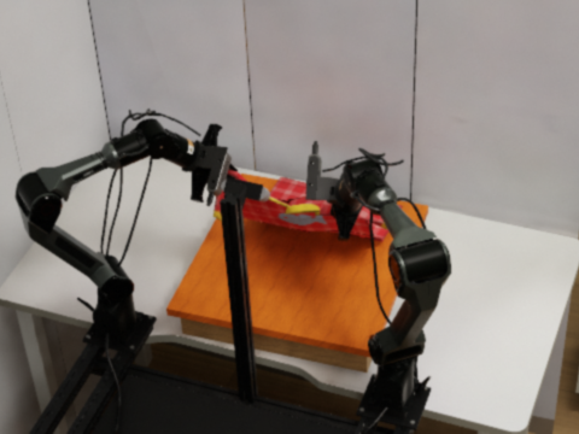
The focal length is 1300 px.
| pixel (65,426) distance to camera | 3.34 meters |
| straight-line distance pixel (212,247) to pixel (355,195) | 0.53 meters |
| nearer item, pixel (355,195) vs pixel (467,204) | pixel (355,195) |
